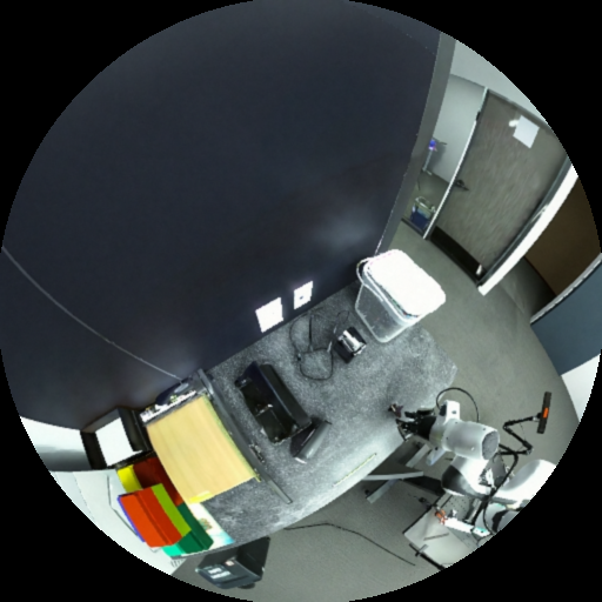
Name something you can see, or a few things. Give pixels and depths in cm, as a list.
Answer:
- black hole punch (281, 419): 51.1 cm
- paper cutter (196, 452): 48.2 cm
- black boxy gadget (350, 345): 64.1 cm
- clear plastic tub (403, 273): 61.2 cm

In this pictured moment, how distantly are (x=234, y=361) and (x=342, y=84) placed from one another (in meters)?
0.817

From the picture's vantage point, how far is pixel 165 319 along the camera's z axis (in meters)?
0.381

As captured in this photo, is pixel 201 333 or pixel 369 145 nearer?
pixel 369 145

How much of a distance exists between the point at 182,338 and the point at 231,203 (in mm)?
350

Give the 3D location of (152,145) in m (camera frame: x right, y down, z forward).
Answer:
(-0.177, -0.186, 0.155)

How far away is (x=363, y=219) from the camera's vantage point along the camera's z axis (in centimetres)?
57.2

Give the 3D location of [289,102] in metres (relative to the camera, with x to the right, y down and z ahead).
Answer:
(-0.016, -0.288, 0.208)

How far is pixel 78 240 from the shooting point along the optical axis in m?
0.158

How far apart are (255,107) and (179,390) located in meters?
0.741

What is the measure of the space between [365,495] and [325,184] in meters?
1.817

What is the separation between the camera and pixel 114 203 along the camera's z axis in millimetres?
172

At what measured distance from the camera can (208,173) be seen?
0.236 m

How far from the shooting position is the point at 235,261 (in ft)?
1.321

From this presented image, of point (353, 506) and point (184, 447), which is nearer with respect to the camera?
point (184, 447)

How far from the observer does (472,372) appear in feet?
4.884

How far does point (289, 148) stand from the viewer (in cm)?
27.7

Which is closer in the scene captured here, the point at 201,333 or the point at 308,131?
the point at 308,131
